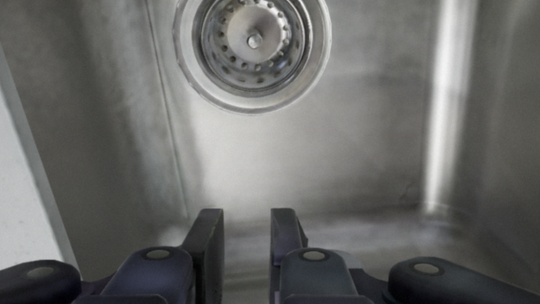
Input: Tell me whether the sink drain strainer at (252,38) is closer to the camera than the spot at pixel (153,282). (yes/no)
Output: no
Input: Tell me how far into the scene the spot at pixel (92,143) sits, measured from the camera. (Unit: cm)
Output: 27.8 cm
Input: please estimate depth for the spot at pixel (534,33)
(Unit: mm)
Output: 253 mm
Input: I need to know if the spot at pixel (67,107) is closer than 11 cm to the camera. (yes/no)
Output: no
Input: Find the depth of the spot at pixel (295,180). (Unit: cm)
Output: 36.9 cm
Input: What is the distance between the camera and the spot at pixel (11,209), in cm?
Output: 20.0 cm
